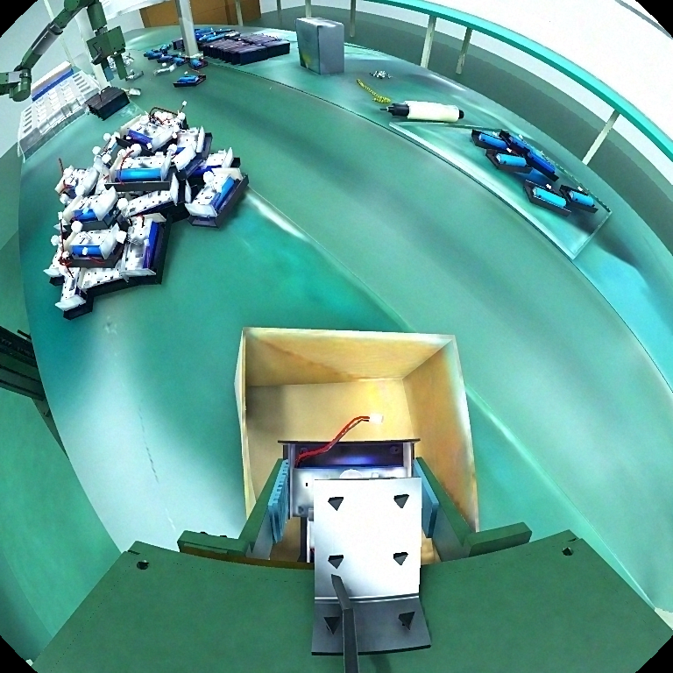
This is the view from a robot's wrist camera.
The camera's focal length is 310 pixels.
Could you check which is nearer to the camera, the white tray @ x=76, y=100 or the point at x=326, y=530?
Pretty sure it's the point at x=326, y=530.
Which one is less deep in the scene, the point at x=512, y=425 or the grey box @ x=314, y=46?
That would be the point at x=512, y=425.
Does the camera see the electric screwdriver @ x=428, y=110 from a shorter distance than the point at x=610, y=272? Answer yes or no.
No.
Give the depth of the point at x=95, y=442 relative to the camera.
Close to 25 cm.
